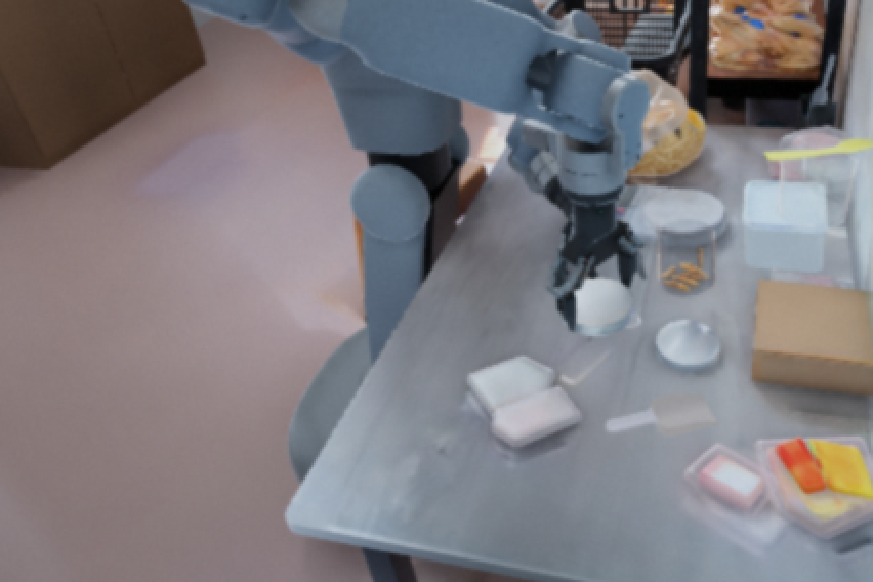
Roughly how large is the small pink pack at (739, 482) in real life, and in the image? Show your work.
Physical size: about 8.9 cm
Edges: (698, 459), (768, 499)
Size in the image = sqrt((768 - 698)^2 + (499 - 459)^2) = 81 px
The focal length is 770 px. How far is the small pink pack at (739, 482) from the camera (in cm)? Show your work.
Distance = focal length * physical size / size in the image = 770 * 8.9 / 81 = 84.6 cm
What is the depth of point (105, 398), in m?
2.195
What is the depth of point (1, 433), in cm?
211.7
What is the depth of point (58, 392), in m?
2.233
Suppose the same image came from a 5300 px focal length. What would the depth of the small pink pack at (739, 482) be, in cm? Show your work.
Distance = focal length * physical size / size in the image = 5300 * 8.9 / 81 = 582.3 cm
